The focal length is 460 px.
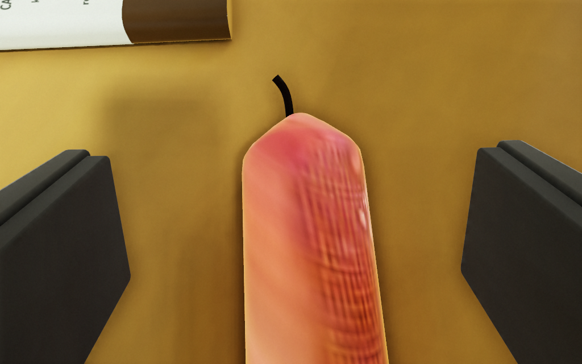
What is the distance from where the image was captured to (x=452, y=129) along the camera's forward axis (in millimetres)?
116

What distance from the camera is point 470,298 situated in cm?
10.1

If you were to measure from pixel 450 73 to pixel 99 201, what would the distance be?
9.6 centimetres

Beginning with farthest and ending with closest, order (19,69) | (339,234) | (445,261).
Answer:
(19,69) > (445,261) > (339,234)

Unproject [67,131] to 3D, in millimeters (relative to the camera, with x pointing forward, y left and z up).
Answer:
(117, 57, 13)

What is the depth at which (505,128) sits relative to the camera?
116mm

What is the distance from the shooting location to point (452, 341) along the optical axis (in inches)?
3.85

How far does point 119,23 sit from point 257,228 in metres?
0.07

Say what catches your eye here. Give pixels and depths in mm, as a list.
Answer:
- candle [296, 287]: 77 mm

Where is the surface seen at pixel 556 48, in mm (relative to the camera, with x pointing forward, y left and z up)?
(125, -73, 37)

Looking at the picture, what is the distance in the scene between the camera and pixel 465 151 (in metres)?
0.11

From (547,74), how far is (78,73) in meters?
0.13

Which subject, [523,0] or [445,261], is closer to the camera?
[445,261]

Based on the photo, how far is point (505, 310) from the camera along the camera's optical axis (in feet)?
0.20

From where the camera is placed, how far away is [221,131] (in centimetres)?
11.7

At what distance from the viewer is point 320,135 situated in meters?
0.09

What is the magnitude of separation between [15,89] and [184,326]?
3.10 inches

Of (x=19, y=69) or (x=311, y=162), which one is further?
(x=19, y=69)
